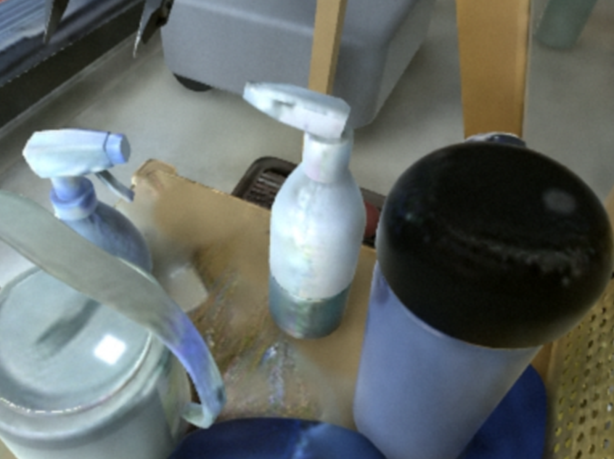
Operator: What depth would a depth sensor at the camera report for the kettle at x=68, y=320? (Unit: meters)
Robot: 0.318
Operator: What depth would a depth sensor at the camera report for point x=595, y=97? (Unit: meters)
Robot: 1.354
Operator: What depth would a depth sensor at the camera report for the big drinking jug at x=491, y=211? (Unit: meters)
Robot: 0.249
